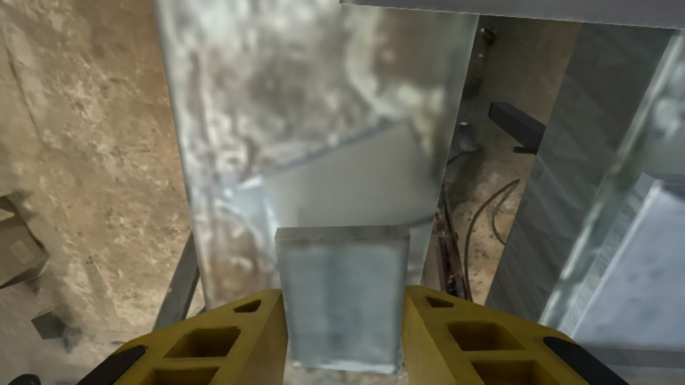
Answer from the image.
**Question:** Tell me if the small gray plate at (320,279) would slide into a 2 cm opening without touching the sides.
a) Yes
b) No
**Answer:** b) No

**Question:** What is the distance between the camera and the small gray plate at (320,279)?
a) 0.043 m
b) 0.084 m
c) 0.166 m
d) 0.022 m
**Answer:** b) 0.084 m

